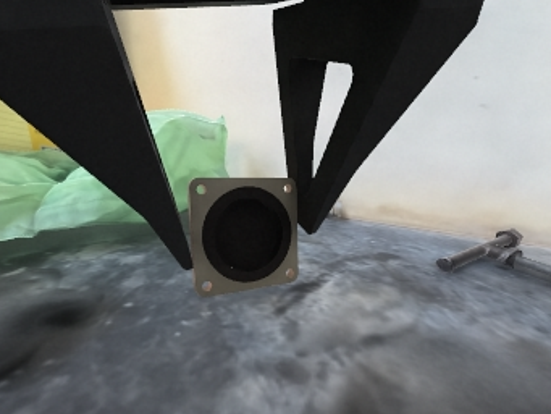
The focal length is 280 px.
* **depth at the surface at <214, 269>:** 3.8 inches
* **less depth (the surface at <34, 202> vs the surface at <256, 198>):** the surface at <256, 198>
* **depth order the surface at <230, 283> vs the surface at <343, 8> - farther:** the surface at <230, 283>
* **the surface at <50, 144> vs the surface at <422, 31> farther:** the surface at <50, 144>
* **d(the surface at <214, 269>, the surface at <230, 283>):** 0.3 inches
